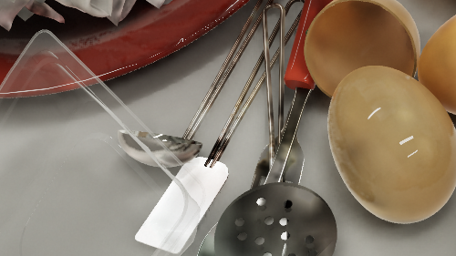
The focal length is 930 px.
Work out how far the brown egg located at (409, 138) is from the camera's viewpoint.
Options: 316 mm | 78 mm | 157 mm | 39 mm
316 mm
How wide is the brown egg located at (409, 138) where the fingers would close on it?
Options: 22 mm | 11 mm | 44 mm
44 mm
